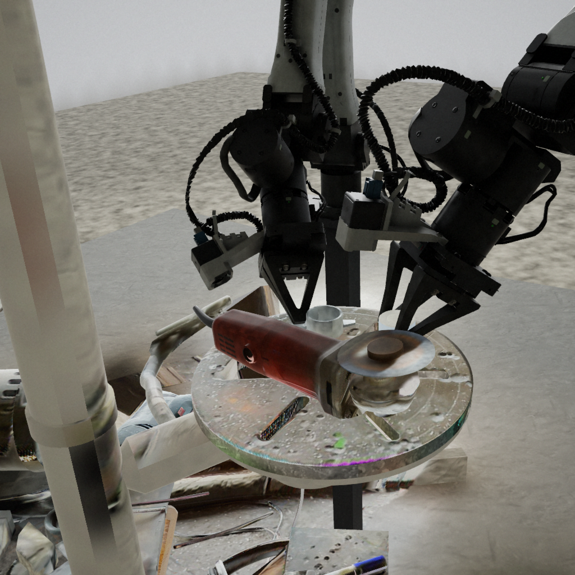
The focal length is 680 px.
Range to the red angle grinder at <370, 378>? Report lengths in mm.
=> About 574 millimetres.
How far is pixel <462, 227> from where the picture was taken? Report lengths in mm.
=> About 597 millimetres.
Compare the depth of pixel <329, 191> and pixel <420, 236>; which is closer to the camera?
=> Pixel <420, 236>.
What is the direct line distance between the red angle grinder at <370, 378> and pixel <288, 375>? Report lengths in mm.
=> About 99 millimetres.
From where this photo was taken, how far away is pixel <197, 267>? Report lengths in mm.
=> About 781 millimetres.
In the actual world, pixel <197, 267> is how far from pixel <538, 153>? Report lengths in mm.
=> About 382 millimetres.
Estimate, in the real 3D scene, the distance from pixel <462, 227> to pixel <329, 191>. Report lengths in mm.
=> About 455 millimetres.
